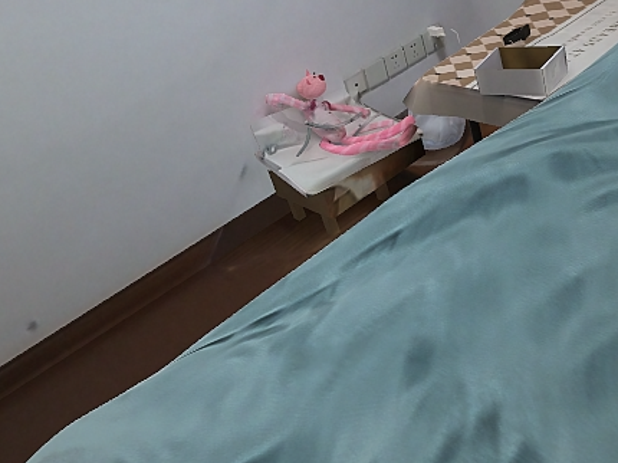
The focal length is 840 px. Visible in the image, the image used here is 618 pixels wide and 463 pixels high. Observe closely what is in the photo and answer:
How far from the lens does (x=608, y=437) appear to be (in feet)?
3.48

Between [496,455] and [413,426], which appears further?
[413,426]

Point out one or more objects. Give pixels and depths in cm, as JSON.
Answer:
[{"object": "pink plush toy", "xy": [335, 134], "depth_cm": 269.9}, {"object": "white box", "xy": [536, 66], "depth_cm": 214.4}]

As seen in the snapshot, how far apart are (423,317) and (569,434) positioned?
0.31 metres

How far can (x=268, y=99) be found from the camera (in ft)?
8.86

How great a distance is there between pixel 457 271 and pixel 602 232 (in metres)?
0.24

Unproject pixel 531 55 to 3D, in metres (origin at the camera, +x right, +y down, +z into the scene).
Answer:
(0.554, -0.439, 2.135)

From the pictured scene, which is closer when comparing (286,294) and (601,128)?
(286,294)

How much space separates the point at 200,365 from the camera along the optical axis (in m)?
1.29

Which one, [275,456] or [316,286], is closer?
[275,456]

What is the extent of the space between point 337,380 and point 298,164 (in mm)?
1484

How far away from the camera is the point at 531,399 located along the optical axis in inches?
44.68

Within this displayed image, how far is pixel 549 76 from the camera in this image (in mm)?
2032

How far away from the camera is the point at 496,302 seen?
131.0 centimetres

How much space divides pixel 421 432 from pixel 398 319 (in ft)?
0.70

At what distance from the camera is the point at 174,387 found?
123.4 centimetres

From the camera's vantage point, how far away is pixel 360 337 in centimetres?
128.7

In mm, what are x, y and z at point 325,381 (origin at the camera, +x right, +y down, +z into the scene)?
(24, 221, 1236)
